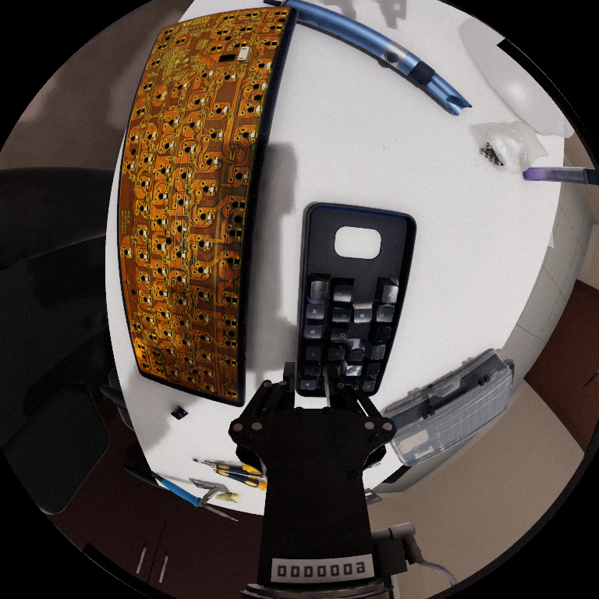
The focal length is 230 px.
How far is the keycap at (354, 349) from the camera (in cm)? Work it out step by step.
Physical span ~ 2.0 cm
Edge pixels: (353, 361), (356, 338)
Span in the image = sqrt((356 - 353)**2 + (361 - 338)**2) = 23 px
Distance from the camera = focal length * physical span / span in the image = 230 * 2.0 / 23 = 20.0 cm
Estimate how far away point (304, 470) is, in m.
0.084
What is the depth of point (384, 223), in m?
0.155
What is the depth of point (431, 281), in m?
0.173
